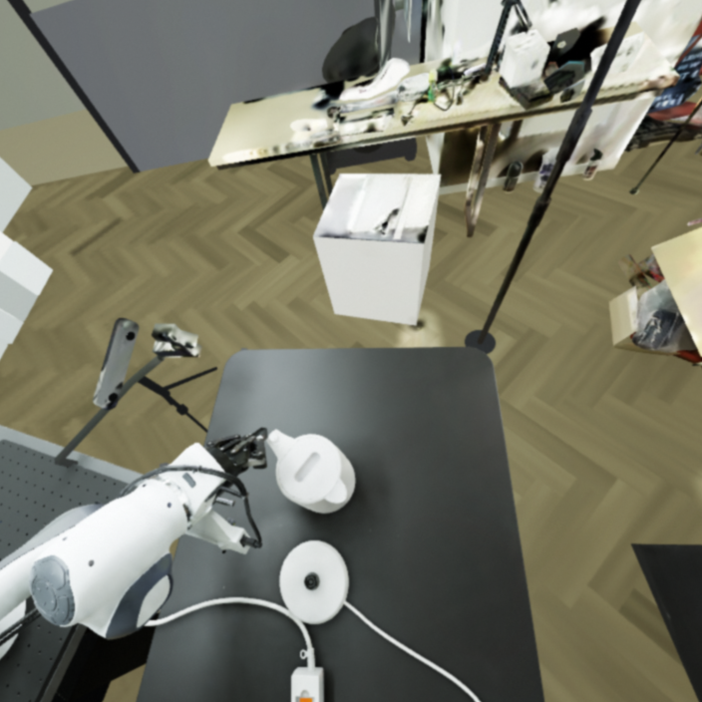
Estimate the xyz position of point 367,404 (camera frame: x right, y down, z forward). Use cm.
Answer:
(3.4, 15.8, 75.8)

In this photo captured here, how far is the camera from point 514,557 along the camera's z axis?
22.39 inches

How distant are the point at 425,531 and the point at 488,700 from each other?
248mm

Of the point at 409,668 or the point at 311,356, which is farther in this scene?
the point at 311,356

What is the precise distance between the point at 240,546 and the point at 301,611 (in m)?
0.257

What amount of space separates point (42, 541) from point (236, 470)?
0.239 m

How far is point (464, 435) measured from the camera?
0.696 m

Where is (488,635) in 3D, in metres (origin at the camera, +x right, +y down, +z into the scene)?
(0.230, 0.504, 0.512)

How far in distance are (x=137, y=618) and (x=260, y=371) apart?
0.577m

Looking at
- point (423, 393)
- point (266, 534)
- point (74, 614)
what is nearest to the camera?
point (74, 614)

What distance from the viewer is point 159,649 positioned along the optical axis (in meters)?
0.532

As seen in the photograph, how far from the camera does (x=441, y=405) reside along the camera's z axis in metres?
0.737

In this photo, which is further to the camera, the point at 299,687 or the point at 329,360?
the point at 329,360

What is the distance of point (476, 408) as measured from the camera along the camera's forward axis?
72.5 cm

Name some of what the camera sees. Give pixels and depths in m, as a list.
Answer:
- white power strip (304, 697): 0.460 m
- kettle power cable (374, 627): 0.523 m
- white electric kettle (326, 481): 0.521 m

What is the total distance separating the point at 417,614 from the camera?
21.02 inches

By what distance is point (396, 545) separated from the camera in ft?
1.949

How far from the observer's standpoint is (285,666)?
0.507 metres
